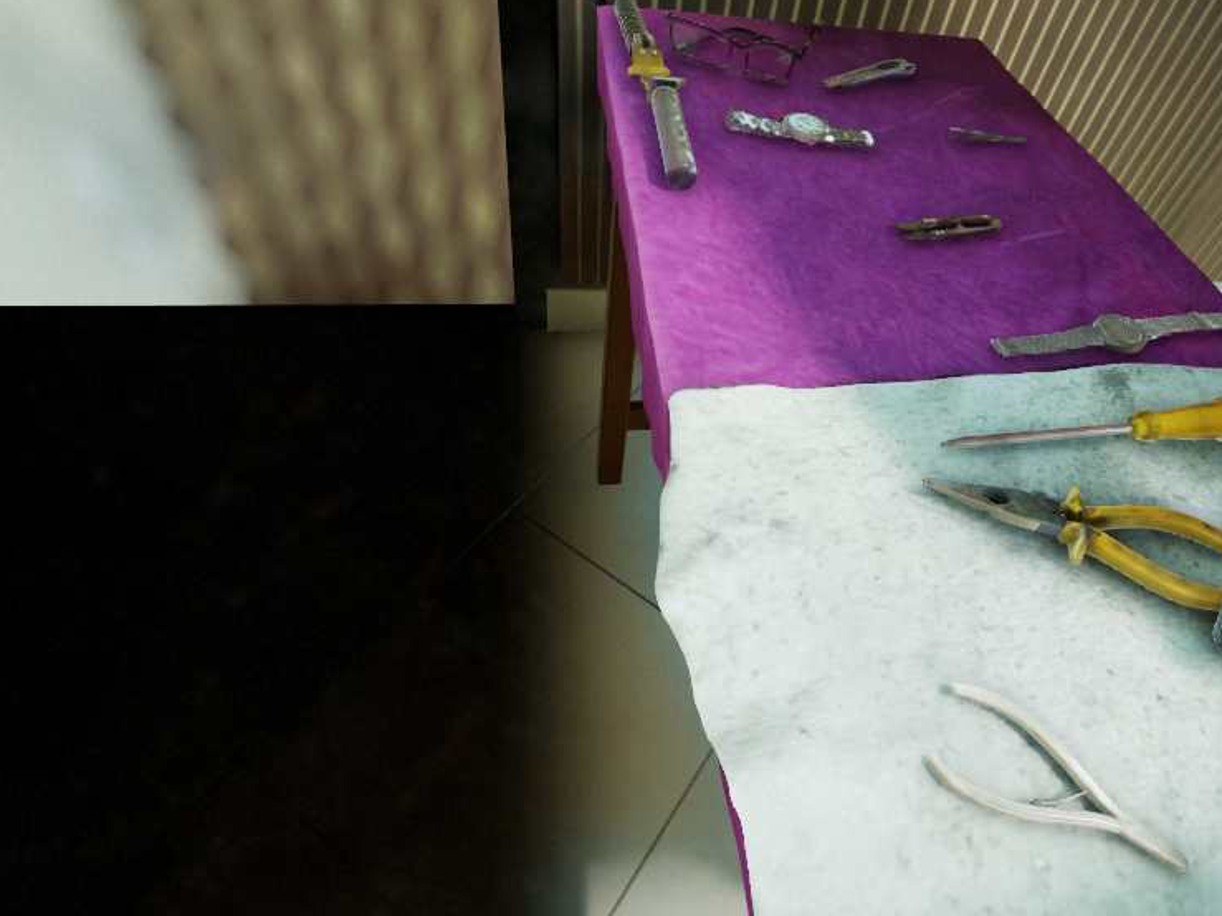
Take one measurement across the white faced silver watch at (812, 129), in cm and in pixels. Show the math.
Physical size ≈ 12.3 cm
Endpoints: (729, 113), (873, 141)
Size in the image = √((873 - 729)² + (141 - 113)²) = 147 px
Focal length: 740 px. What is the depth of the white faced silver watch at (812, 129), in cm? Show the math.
Distance = focal length × physical size / size in the image = 740 × 12.3 / 147 = 61.9 cm
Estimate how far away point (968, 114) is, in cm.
70.9
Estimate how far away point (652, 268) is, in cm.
47.8
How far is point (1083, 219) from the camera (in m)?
0.61
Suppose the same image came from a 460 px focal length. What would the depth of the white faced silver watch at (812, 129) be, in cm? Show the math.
Distance = focal length × physical size / size in the image = 460 × 12.3 / 147 = 38.5 cm
